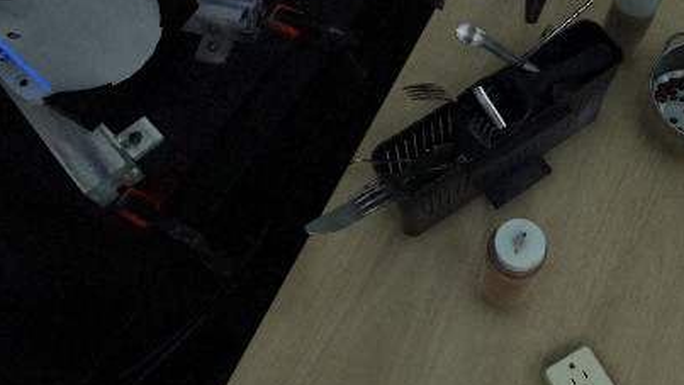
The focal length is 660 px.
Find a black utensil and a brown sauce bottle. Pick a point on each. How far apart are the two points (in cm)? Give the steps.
Black utensil: pixel (538, 80), depth ≈ 59.8 cm
Brown sauce bottle: pixel (503, 297), depth ≈ 59.2 cm
Gap in the image plane ≈ 19.8 cm
Depth gap = 59.8 - 59.2 = 0.6 cm
Total distance = √(gap in the image plane² + depth gap²) = √(19.8² + 0.6²) = 19.8 cm
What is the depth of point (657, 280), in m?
0.657
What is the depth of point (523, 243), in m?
0.507
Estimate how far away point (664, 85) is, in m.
0.730
